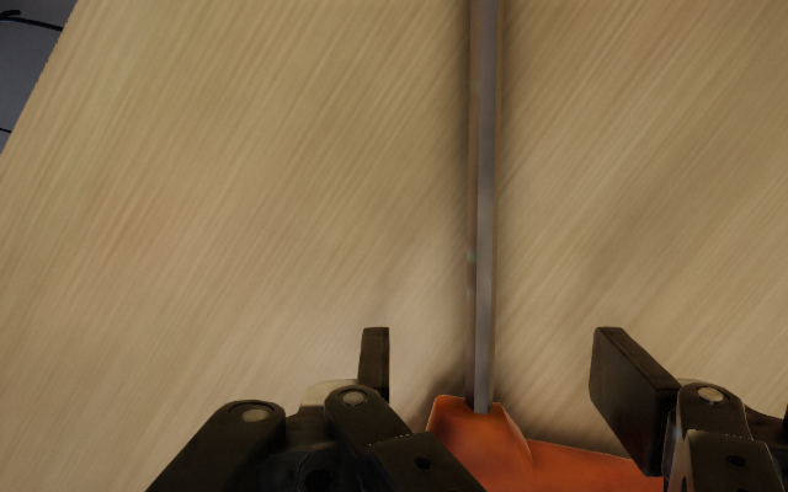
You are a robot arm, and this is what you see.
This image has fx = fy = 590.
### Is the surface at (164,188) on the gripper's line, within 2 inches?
no

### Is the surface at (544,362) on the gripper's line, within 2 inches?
yes

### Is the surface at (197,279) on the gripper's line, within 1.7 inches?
no

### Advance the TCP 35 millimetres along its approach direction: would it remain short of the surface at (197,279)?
no

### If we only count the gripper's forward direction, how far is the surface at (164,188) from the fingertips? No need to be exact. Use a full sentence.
In the gripper's forward direction, the gap from the tips to the surface at (164,188) measures 2 centimetres.

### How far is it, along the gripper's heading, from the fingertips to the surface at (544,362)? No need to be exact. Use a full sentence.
The fingertips would draw even with the surface at (544,362) after a forward move of 2 centimetres.

